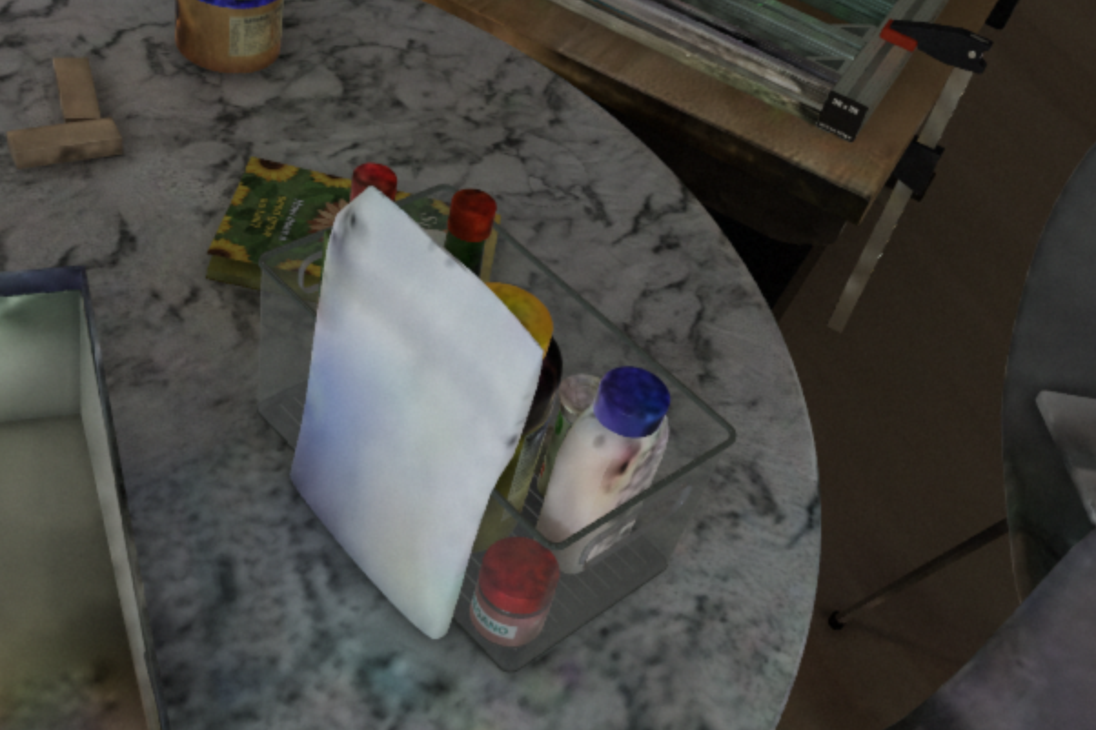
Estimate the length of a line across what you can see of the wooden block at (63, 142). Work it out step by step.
True size ≈ 7.7 cm
Edges: (9, 150), (120, 134)
Apparent size = √((120 - 9)² + (150 - 134)²) = 112 px
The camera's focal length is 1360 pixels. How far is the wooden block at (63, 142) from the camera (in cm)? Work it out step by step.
Depth = focal length · true size / apparent size = 1360 · 7.7 / 112 = 93.5 cm
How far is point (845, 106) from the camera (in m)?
1.222
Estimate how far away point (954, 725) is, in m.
1.128
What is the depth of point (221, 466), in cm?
82.7
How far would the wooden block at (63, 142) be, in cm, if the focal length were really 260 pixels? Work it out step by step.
Depth = focal length · true size / apparent size = 260 · 7.7 / 112 = 17.9 cm
